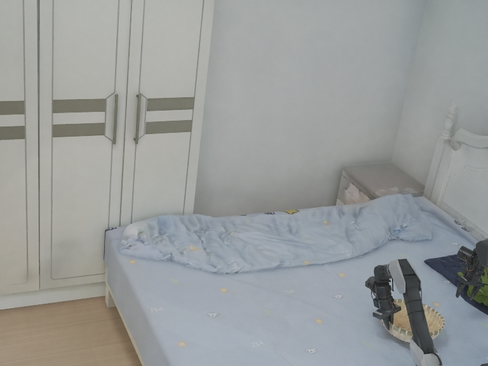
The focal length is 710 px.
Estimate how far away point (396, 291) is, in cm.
336.1
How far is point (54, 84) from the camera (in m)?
3.176
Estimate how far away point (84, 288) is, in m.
3.750
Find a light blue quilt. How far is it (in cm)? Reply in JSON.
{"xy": [303, 245], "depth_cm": 361.0}
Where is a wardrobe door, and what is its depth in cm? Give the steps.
Location: (86, 83)
Opposite edges: (39, 144), (123, 144)
Span in pixels = 123 − 39 = 84 px
Real span ≈ 39.1 cm
Depth = focal length × real span / span in pixels = 710 × 39.1 / 84 = 330.5 cm
